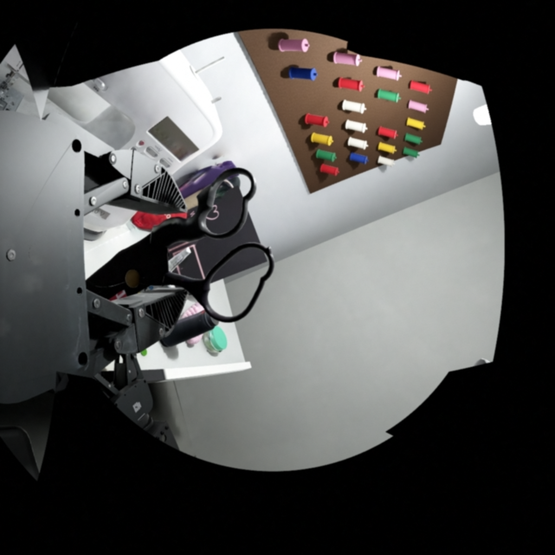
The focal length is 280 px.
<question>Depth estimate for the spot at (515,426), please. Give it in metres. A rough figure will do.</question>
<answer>About 0.01 m from the camera.</answer>
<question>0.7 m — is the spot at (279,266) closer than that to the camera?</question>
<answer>no</answer>
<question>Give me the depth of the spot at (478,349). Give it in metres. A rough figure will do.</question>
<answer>1.12 m.</answer>
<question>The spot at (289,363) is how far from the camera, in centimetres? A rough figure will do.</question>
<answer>About 141 cm from the camera.</answer>
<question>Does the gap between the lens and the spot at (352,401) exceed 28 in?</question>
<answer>yes</answer>
